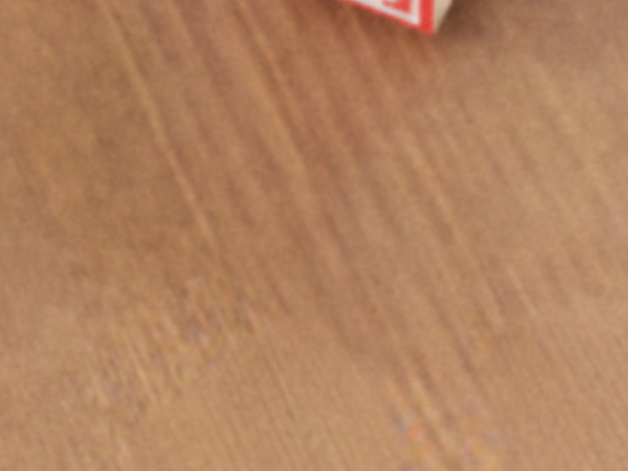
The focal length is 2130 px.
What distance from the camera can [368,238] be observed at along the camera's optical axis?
1.317 feet

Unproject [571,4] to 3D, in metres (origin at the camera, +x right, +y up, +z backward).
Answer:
(0.049, 0.044, -0.412)

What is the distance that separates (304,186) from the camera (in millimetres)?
405

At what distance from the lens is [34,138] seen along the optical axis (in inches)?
16.15

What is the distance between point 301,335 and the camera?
0.397m

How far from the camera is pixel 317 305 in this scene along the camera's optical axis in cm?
39.8

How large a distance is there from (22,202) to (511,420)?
0.101 m

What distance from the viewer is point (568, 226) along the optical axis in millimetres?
400

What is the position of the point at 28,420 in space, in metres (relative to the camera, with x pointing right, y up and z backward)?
(-0.053, -0.035, -0.395)

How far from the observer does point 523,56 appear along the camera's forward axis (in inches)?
16.13

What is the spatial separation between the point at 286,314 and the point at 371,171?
32mm

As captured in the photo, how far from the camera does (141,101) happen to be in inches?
16.19

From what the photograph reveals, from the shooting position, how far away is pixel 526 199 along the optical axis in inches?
15.82

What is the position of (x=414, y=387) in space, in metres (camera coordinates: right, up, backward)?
(0.018, -0.028, -0.393)

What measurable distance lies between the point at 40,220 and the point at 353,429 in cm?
7.2

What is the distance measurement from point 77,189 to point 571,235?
0.308 ft
